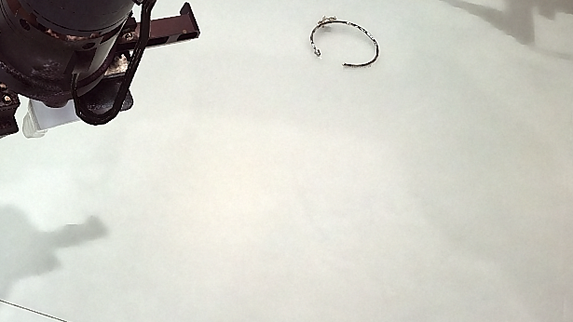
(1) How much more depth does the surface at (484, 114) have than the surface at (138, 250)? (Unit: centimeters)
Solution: 17.7 cm
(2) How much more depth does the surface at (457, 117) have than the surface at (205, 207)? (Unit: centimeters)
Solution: 12.6 cm
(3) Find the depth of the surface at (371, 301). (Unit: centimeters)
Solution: 63.9 cm
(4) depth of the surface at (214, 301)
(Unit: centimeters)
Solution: 61.5 cm
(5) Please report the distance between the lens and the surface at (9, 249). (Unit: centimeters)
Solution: 61.5 cm
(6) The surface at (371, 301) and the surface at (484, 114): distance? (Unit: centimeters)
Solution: 23.0 cm
